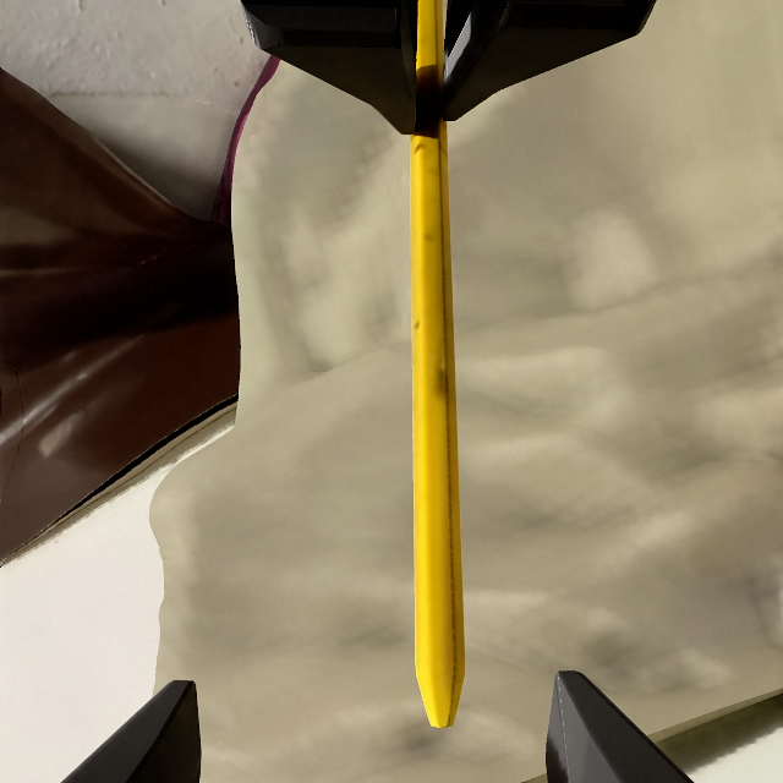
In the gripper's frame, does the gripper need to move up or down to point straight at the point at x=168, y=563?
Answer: Shift down.
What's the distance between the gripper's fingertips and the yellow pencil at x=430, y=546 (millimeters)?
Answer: Roughly 38 millimeters.
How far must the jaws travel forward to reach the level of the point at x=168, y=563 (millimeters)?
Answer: 142 millimeters along the approach axis.
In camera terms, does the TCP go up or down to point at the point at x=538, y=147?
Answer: Up, as the camera sees it.
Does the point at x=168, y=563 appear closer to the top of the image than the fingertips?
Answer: Yes.
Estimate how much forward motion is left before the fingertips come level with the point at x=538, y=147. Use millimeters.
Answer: 262 millimeters from the fingertips.
